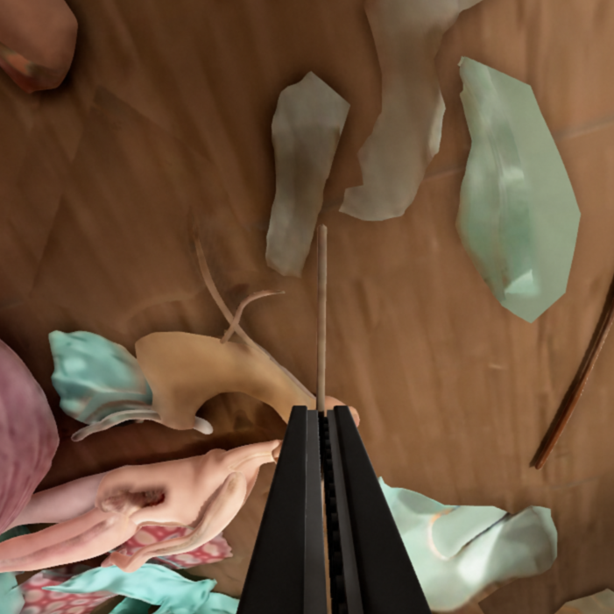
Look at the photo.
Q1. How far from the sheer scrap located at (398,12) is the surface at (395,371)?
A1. approximately 5.4 in

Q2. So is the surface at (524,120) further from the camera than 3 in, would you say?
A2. yes

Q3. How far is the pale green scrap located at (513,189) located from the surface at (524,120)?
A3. approximately 0.9 in

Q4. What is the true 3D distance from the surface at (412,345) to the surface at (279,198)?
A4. approximately 3.5 in

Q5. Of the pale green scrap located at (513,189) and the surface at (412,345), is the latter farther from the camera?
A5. yes

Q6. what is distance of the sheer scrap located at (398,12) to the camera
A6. approximately 4.5 in

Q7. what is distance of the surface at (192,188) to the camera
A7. approximately 5.3 in

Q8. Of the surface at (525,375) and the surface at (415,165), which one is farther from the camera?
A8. the surface at (525,375)

